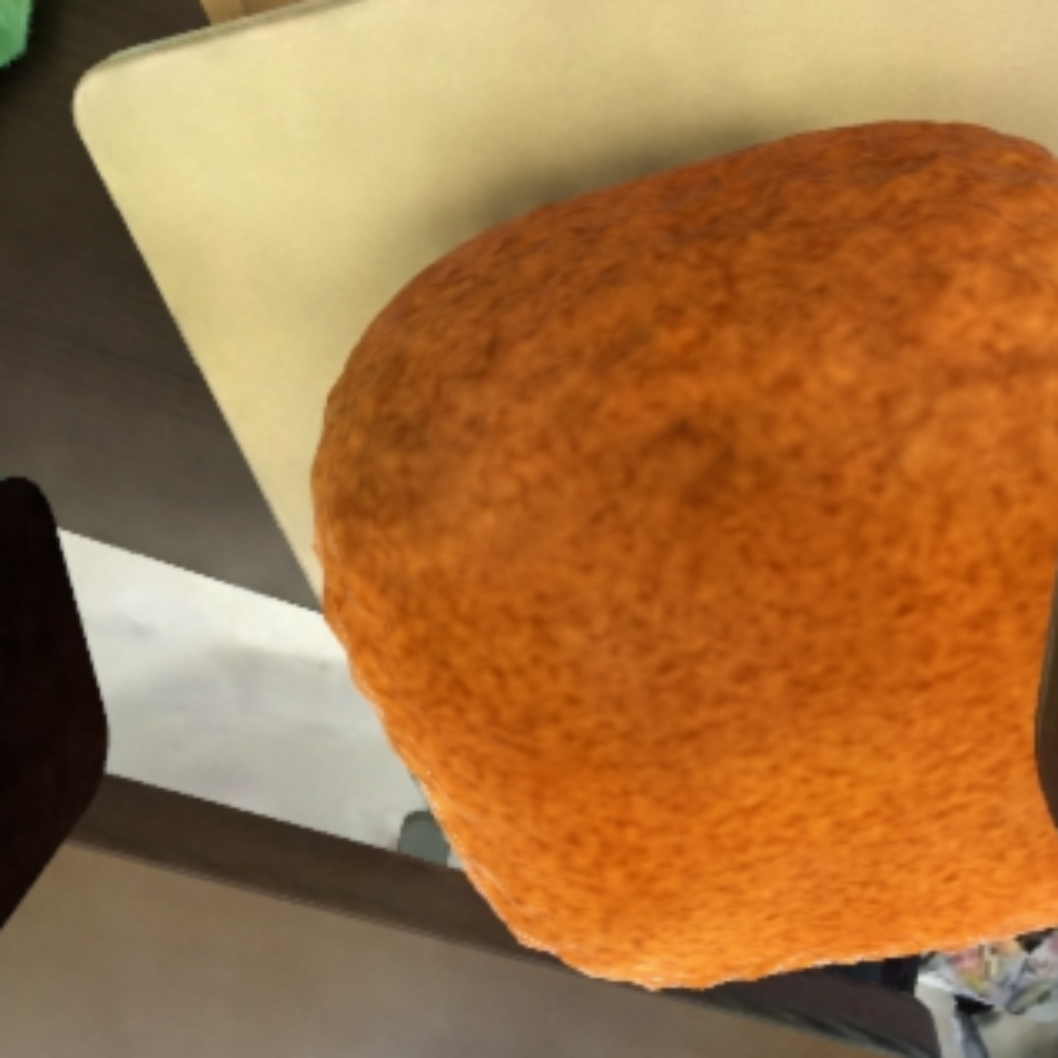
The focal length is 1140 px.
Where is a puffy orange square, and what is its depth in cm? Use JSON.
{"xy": [639, 508], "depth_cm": 10.1}
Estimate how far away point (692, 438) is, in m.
0.10
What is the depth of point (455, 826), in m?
0.13
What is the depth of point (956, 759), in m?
0.12
